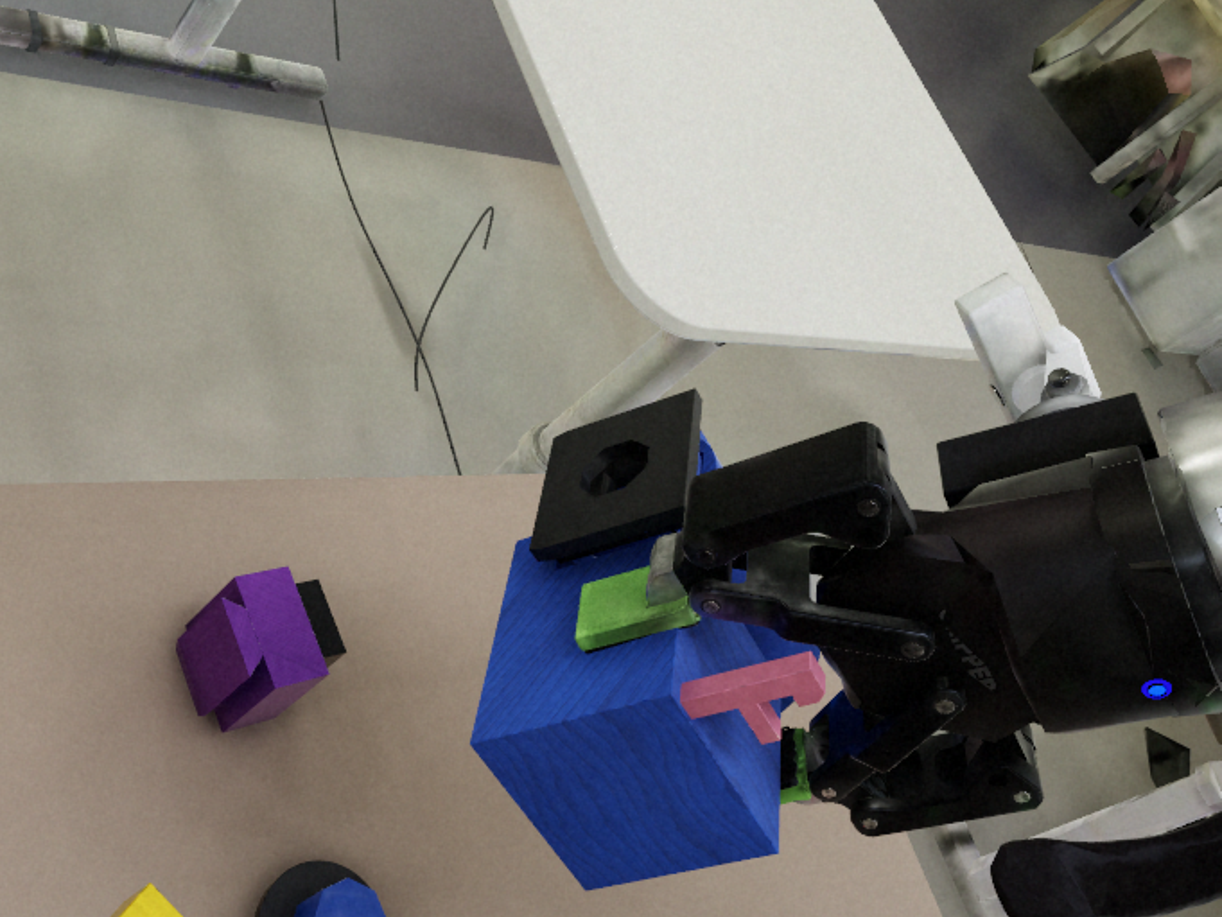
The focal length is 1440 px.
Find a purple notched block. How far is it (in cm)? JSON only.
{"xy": [253, 670], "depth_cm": 60.3}
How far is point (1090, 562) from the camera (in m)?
0.372
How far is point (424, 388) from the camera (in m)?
2.131
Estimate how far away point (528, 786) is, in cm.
43.1
